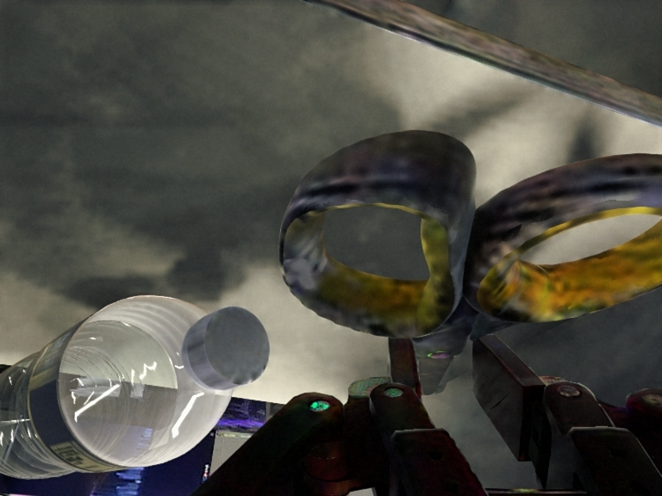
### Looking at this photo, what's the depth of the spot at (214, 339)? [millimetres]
The distance between the lens and the spot at (214, 339) is 156 mm.

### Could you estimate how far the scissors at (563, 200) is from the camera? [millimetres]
The depth of the scissors at (563, 200) is 86 mm.

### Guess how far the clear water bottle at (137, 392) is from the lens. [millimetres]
The image puts the clear water bottle at (137, 392) at a depth of 165 mm.

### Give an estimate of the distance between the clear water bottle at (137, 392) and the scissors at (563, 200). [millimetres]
The estimated distance from the scissors at (563, 200) to the clear water bottle at (137, 392) is 141 mm.

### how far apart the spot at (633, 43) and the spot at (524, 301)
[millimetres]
The distance of the spot at (633, 43) from the spot at (524, 301) is about 152 mm.

